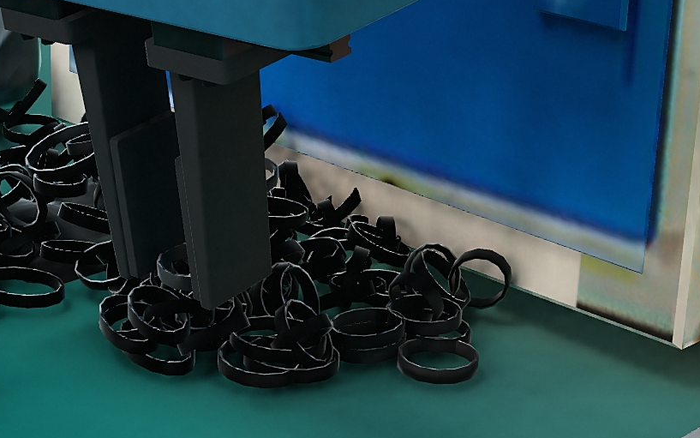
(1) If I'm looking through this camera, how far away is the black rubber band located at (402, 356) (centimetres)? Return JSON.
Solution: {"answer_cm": 48.4}
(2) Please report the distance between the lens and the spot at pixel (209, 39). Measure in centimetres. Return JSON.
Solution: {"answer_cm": 39.6}
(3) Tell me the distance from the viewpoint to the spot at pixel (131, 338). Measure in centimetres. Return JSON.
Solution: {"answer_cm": 48.1}
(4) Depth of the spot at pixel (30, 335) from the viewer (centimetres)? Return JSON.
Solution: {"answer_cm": 50.1}
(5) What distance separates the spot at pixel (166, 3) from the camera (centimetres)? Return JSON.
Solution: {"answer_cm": 39.4}
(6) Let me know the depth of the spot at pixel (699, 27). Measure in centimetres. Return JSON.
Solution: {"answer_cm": 45.1}
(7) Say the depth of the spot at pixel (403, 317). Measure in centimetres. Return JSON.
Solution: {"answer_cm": 49.7}
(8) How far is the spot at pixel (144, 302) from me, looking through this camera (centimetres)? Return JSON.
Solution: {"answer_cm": 49.5}
